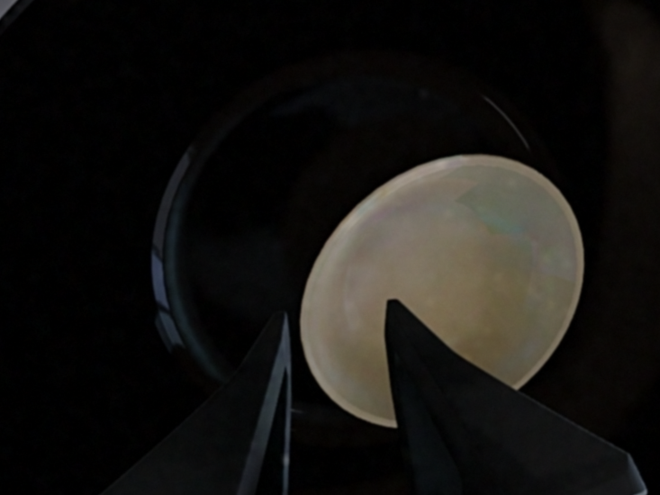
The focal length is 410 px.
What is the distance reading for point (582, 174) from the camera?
0.152 m

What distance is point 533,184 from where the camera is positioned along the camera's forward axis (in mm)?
139

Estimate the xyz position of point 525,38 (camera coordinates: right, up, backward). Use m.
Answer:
(0.058, 0.059, -0.100)

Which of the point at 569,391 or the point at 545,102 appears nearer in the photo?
the point at 545,102

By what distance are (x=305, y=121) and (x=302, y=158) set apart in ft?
0.051

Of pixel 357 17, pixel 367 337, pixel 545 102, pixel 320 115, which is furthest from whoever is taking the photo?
pixel 367 337

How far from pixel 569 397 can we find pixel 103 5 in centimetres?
20.8

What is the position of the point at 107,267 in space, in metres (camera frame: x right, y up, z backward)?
(-0.076, -0.009, -0.129)

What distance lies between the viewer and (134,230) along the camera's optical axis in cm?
15.0

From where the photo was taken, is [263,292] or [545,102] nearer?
[545,102]

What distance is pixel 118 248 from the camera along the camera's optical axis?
13.8 cm

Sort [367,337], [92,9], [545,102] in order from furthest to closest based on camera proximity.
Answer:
[367,337] > [545,102] > [92,9]

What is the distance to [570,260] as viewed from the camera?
0.508 feet

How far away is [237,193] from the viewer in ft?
0.559

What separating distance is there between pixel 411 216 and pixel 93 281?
0.127m

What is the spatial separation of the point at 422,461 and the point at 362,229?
9.7 centimetres

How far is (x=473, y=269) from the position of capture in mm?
190

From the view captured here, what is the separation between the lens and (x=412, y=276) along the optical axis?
188mm

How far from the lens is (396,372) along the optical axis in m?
0.101

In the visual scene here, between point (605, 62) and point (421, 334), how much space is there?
0.085 metres

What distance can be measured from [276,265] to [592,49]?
148 millimetres

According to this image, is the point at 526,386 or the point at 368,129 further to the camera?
the point at 526,386

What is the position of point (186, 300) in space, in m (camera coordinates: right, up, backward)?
(-0.066, -0.026, -0.183)
